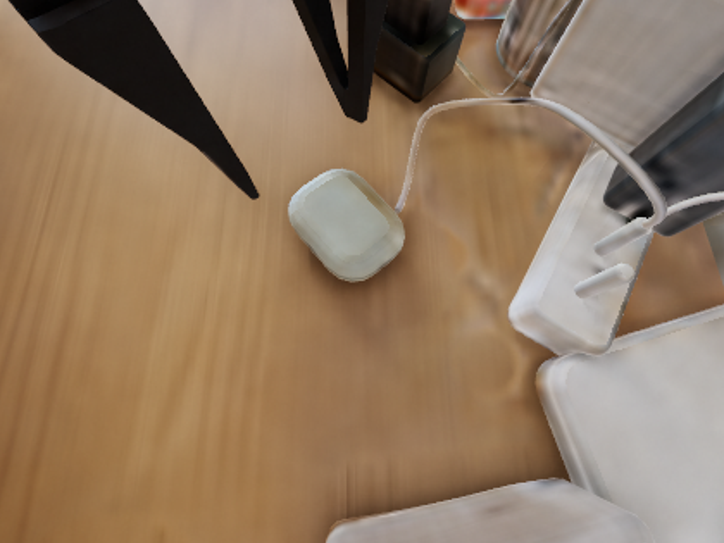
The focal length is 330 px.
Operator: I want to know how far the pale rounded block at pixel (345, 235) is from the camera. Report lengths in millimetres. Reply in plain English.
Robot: Somewhere near 160 millimetres.
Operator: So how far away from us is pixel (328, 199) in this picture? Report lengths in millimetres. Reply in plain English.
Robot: 166 millimetres, roughly.
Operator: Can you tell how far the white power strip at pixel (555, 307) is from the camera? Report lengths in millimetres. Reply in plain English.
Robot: Around 143 millimetres.
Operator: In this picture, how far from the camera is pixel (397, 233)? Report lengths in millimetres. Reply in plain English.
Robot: 162 millimetres.
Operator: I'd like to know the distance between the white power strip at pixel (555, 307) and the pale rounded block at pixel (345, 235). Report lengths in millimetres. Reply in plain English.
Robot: Approximately 102 millimetres.
